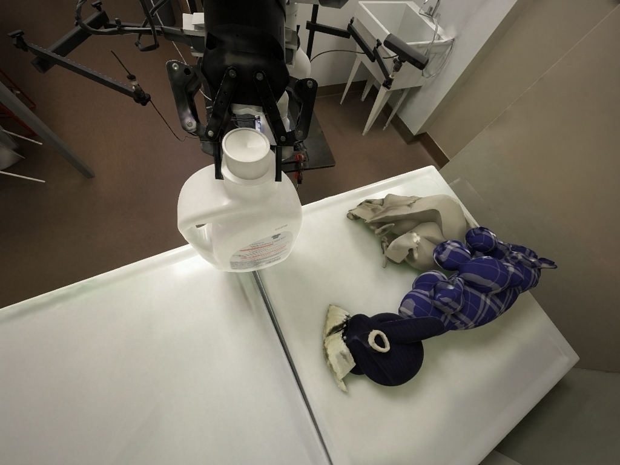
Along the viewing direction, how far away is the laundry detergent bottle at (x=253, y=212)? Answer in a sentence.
The depth at the laundry detergent bottle at (x=253, y=212) is 26.7 centimeters.

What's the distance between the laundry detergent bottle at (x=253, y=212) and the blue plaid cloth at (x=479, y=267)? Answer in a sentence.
The distance of the laundry detergent bottle at (x=253, y=212) from the blue plaid cloth at (x=479, y=267) is about 45.9 centimeters.

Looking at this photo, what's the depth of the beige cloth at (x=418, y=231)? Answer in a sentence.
The z-distance from the camera to the beige cloth at (x=418, y=231) is 55.6 centimeters.

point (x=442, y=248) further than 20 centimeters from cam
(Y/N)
Y.

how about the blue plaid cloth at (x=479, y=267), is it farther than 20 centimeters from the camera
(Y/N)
Y.

